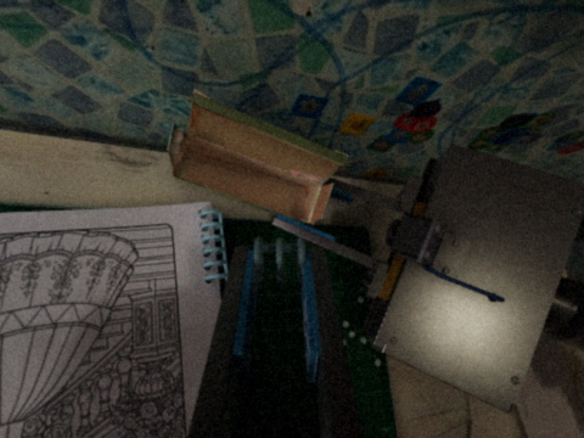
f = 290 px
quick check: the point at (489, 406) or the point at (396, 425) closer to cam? point at (396, 425)
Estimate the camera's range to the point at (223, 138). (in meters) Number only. 0.173
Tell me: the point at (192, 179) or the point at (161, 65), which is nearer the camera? point at (161, 65)
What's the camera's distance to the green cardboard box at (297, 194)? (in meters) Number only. 0.248
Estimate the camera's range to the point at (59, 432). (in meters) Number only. 0.151
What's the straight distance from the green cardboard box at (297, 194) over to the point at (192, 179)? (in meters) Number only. 0.087
